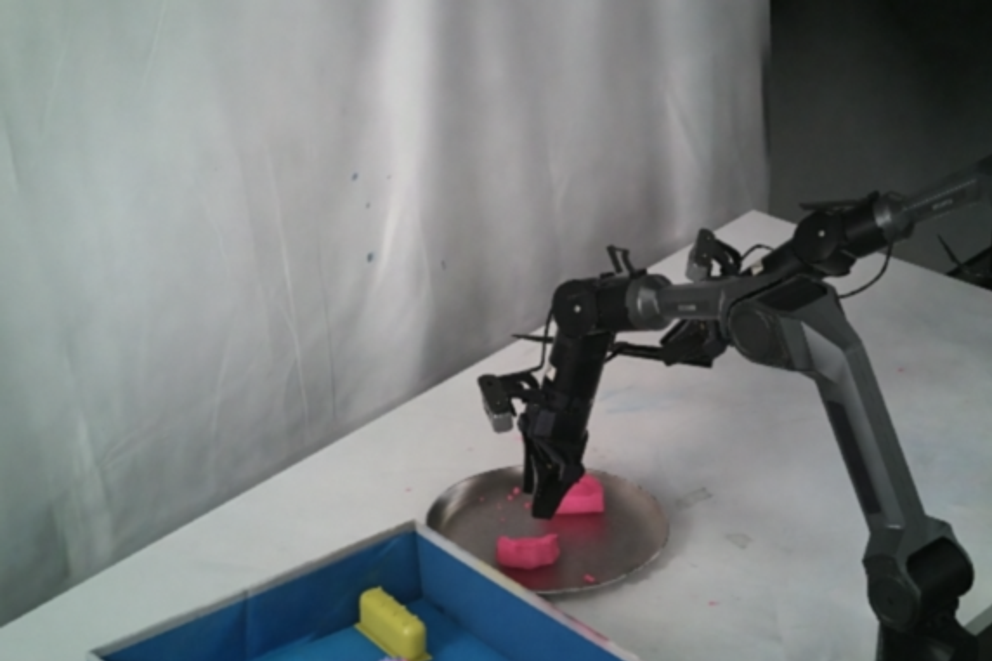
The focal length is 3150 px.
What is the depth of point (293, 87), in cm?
347.7
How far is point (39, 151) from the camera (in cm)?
320.6
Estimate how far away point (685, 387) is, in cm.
367.8
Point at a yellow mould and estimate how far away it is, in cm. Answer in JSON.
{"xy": [385, 623], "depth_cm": 315.7}
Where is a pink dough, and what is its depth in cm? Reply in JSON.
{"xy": [528, 550], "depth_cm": 330.6}
